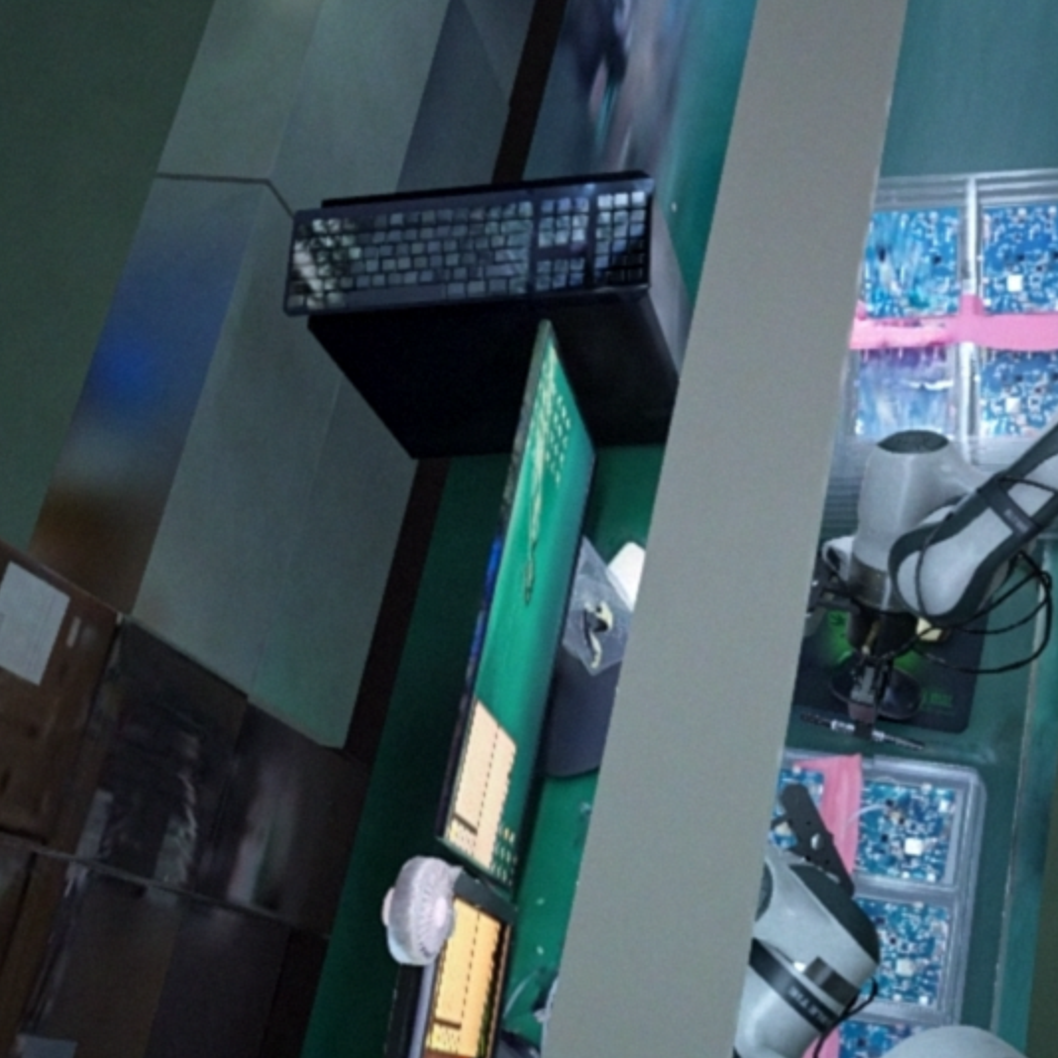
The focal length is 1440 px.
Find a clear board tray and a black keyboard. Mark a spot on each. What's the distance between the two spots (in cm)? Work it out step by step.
Clear board tray: pixel (971, 823), depth ~ 159.8 cm
Black keyboard: pixel (353, 260), depth ~ 164.5 cm
Offset in the image plane ~ 94.7 cm
Depth offset = 164.5 - 159.8 = 4.7 cm
Distance = sqrt(offset in the image plane**2 + depth offset**2) = sqrt(94.7**2 + 4.7**2) = 94.8 cm
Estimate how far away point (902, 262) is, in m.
1.700
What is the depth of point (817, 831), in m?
1.326
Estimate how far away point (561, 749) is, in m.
1.787
